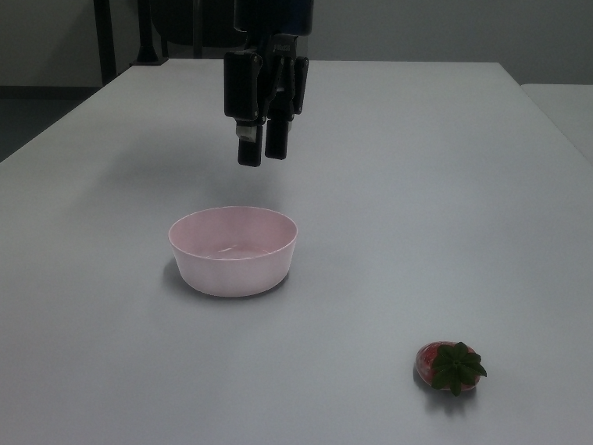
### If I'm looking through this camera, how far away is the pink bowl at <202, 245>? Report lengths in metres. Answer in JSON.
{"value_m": 0.715}

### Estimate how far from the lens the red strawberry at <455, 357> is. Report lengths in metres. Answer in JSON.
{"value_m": 0.503}

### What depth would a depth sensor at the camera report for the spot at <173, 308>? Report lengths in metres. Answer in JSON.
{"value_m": 0.631}

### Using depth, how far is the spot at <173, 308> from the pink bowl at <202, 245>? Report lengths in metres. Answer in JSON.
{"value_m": 0.100}

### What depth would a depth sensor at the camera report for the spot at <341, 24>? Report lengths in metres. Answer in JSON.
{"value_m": 2.088}

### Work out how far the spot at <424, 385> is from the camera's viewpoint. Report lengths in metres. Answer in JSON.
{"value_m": 0.530}

